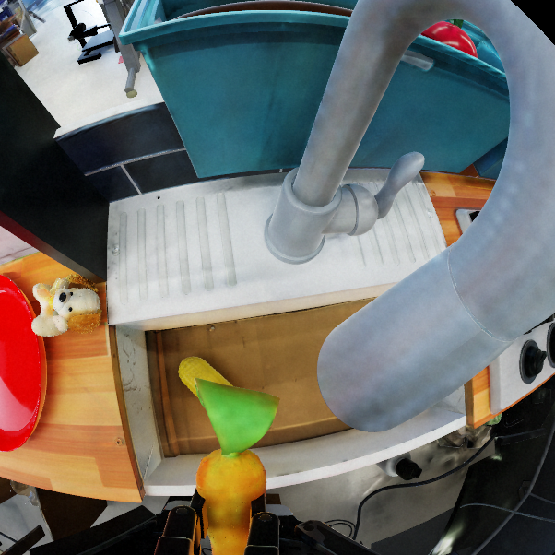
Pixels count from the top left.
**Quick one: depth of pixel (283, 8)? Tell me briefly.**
9.8 cm.

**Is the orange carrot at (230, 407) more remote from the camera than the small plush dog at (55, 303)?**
no

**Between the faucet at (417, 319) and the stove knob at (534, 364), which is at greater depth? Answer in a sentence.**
I'd go with the stove knob.

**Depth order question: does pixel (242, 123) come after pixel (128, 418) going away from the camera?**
no

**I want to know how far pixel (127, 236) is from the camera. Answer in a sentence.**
Its depth is about 21.1 cm.

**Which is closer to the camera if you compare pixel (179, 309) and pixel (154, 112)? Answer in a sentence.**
The nearer one is pixel (154, 112).

